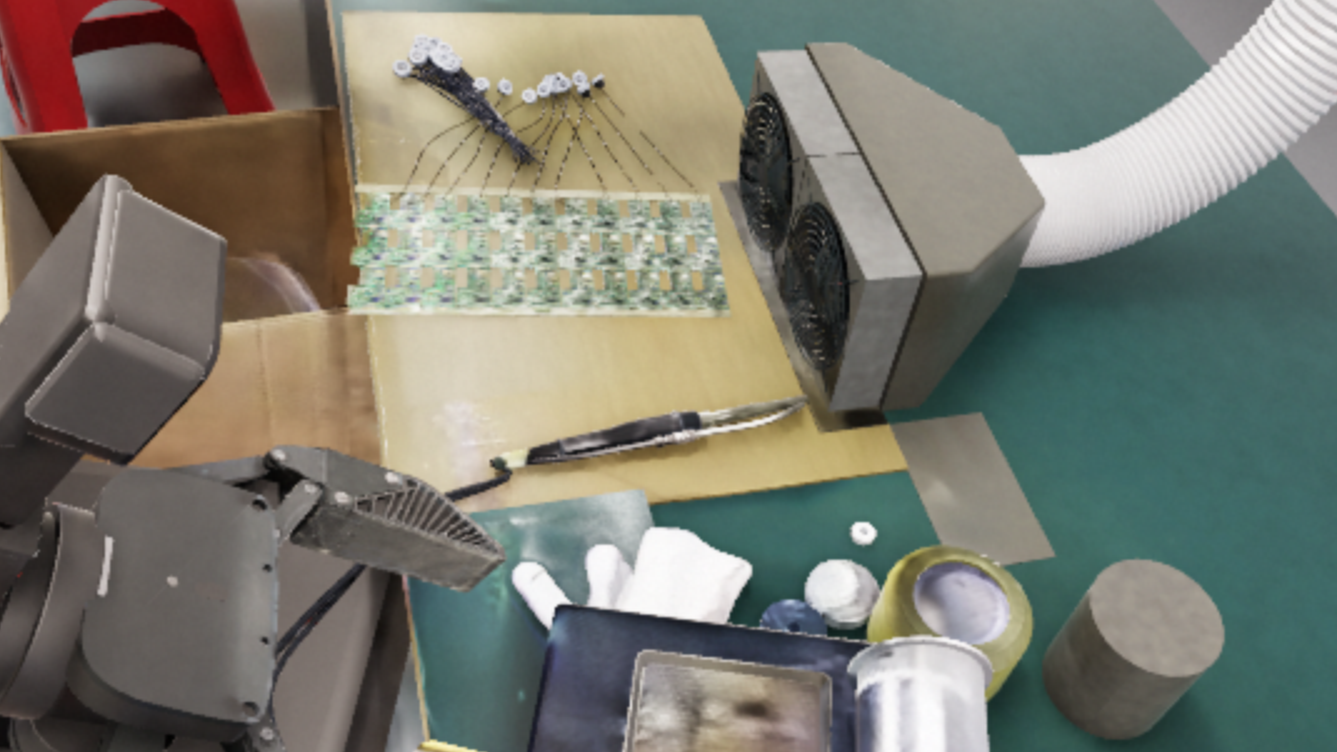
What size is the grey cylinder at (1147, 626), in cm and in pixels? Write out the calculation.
Real size ≈ 10.9 cm
Edge pixels: (1064, 714), (1193, 579)
Size in pixels = √((1193 − 1064)² + (714 − 579)²) = 187 px
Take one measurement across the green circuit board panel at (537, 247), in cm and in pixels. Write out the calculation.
Real size ≈ 26.6 cm
Edge pixels: (362, 245), (719, 250)
Size in pixels = √((719 − 362)² + (250 − 245)²) = 357 px
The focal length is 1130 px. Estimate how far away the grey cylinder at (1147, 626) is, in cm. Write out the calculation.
Depth = focal length × real size ÷ size in pixels = 1130 × 10.9 ÷ 187 = 65.9 cm
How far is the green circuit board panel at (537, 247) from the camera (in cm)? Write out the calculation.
Depth = focal length × real size ÷ size in pixels = 1130 × 26.6 ÷ 357 = 84.2 cm
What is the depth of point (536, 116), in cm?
95.2
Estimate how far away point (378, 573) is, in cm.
124.0
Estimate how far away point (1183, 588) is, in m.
0.66
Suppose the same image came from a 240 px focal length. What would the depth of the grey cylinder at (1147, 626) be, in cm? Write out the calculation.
Depth = focal length × real size ÷ size in pixels = 240 × 10.9 ÷ 187 = 14.0 cm
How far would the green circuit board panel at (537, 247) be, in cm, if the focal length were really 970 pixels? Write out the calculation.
Depth = focal length × real size ÷ size in pixels = 970 × 26.6 ÷ 357 = 72.3 cm
